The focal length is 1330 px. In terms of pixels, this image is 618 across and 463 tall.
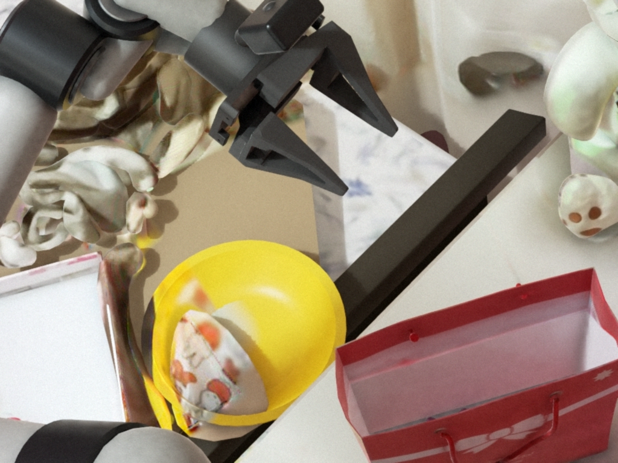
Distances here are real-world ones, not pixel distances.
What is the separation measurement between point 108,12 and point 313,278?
1.765ft

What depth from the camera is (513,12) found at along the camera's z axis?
1366 millimetres

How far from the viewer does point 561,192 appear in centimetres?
116.3

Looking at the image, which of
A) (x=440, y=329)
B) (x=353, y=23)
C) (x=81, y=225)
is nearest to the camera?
(x=440, y=329)

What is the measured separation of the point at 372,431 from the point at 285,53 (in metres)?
0.38

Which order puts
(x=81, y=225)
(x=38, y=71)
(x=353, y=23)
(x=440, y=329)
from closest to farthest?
(x=38, y=71) < (x=440, y=329) < (x=81, y=225) < (x=353, y=23)

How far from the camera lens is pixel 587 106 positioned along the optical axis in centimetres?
116.1

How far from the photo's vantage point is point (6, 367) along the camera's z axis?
142.1cm

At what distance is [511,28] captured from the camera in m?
1.39

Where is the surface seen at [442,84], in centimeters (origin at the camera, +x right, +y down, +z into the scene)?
(16.2, -17.9, 161.0)

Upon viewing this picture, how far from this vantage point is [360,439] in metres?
0.91

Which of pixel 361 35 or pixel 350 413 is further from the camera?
pixel 361 35

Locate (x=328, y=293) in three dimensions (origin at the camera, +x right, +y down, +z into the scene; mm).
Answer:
(19, 64, 1353)

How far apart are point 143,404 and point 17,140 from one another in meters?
0.50

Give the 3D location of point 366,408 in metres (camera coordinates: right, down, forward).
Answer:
(0.047, 0.144, 1.076)

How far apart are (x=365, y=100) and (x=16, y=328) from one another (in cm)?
66.0

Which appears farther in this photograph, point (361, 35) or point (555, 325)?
point (361, 35)

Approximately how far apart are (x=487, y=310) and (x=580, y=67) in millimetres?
307

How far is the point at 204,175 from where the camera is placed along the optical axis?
151.5 centimetres

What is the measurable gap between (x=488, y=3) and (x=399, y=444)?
601mm

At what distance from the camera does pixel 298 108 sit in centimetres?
153.3

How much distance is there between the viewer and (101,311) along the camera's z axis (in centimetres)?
140.8

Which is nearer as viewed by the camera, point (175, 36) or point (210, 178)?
point (175, 36)
